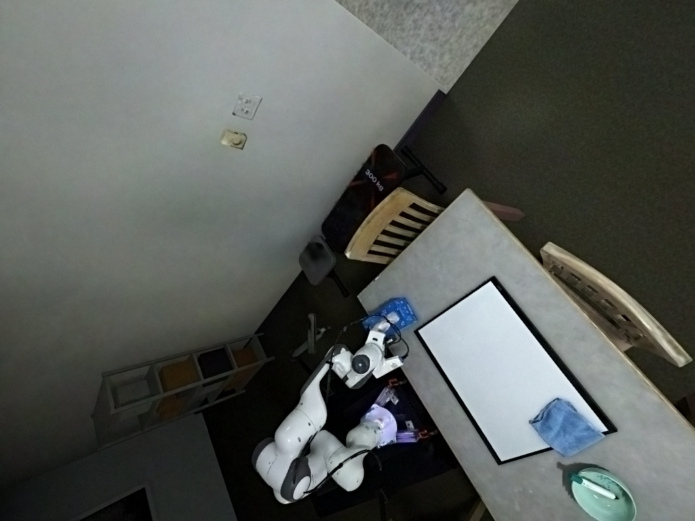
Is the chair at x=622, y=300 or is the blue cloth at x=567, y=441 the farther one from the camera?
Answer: The blue cloth
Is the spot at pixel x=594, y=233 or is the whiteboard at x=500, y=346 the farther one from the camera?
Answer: The spot at pixel x=594, y=233
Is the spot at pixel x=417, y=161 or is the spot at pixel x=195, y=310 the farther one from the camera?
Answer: The spot at pixel x=195, y=310
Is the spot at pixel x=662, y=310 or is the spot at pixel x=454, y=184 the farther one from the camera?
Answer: The spot at pixel x=454, y=184
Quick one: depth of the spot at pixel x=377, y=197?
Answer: 194 centimeters
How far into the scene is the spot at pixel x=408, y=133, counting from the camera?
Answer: 213 centimeters
